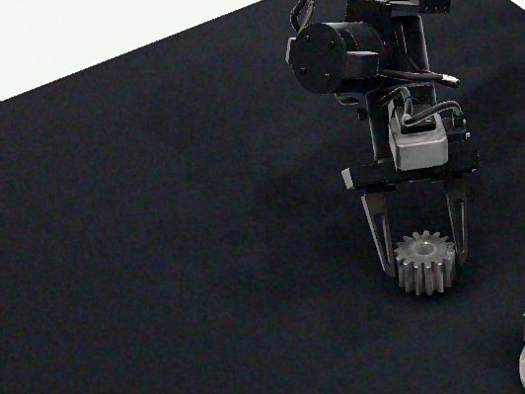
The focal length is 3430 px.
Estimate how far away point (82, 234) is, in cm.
291.1
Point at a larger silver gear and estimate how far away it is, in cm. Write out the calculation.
Position in the image: (431, 258)
Endpoints: (423, 235), (427, 293)
Apparent size = √((427 - 423)² + (293 - 235)²) = 58 px
Real size ≈ 5.0 cm
Distance from the camera = focal length × real size / apparent size = 3430 × 5.0 / 58 = 295.7 cm
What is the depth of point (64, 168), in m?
2.994
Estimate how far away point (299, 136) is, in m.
3.025
